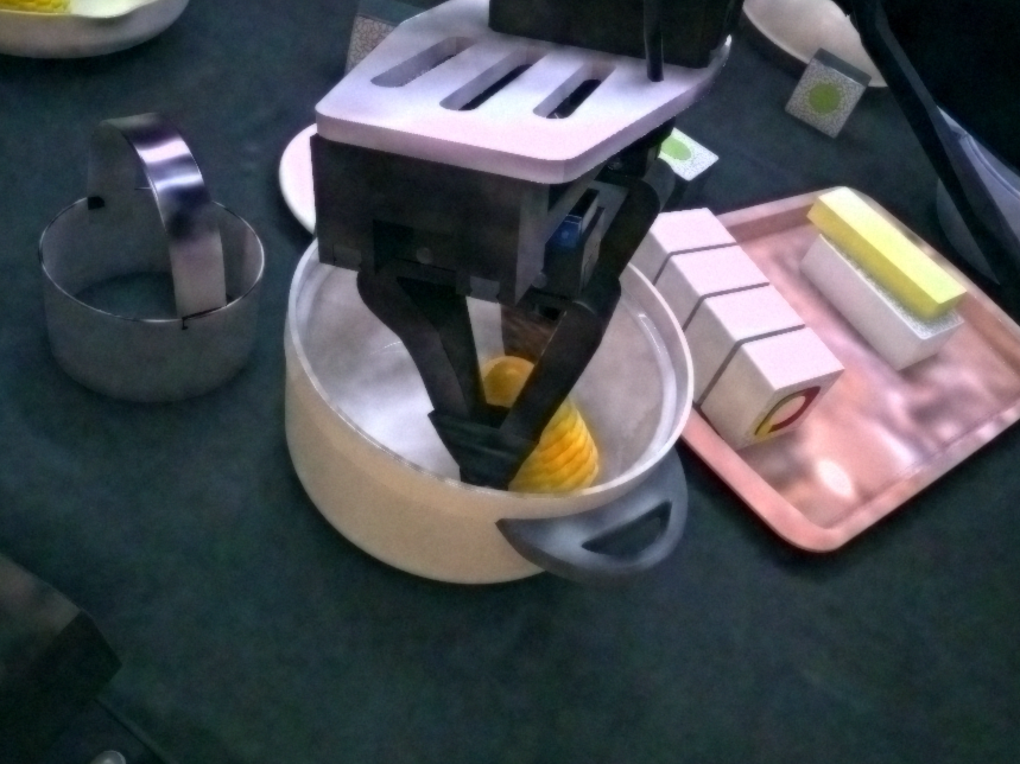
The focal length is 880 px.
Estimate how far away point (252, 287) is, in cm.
25.3
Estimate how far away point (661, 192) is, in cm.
23.7
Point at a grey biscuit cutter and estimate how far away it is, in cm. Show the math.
Position in the image: (94, 241)
Endpoints: (133, 116), (170, 400)
Span in pixels = sqrt((170 - 133)**2 + (400 - 116)**2) = 286 px
True span ~ 8.1 cm
Depth = focal length * true span / span in pixels = 880 * 8.1 / 286 = 24.9 cm
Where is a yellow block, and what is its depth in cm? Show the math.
Position in the image: (901, 274)
Endpoints: (818, 196), (949, 309)
Span in pixels = sqrt((949 - 818)**2 + (309 - 196)**2) = 173 px
True span ~ 7.7 cm
Depth = focal length * true span / span in pixels = 880 * 7.7 / 173 = 39.2 cm
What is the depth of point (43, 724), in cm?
17.3
